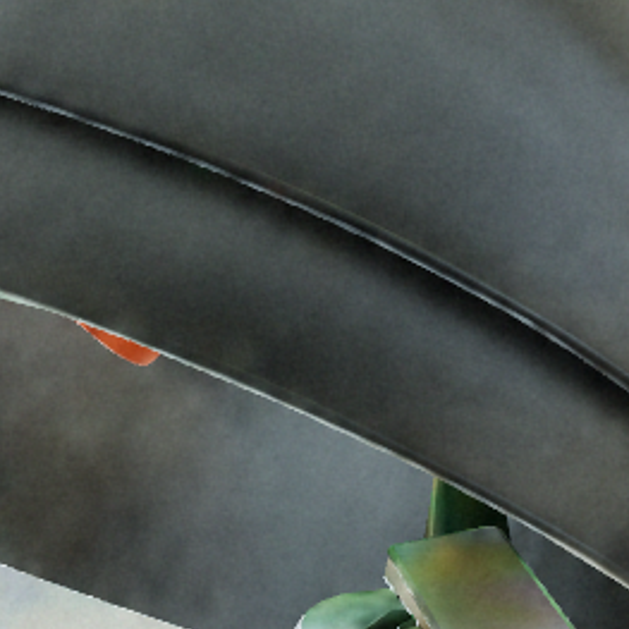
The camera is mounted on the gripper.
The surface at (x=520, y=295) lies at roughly 0.129 m from the camera.
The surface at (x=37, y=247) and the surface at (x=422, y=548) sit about 0.037 m from each other.
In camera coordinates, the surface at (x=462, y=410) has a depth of 0.125 m.
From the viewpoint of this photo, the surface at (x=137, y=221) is 0.120 m away.
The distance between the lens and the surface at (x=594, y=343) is 0.132 m.
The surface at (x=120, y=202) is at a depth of 0.121 m.
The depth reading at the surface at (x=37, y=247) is 0.118 m.
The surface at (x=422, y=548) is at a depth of 0.120 m.
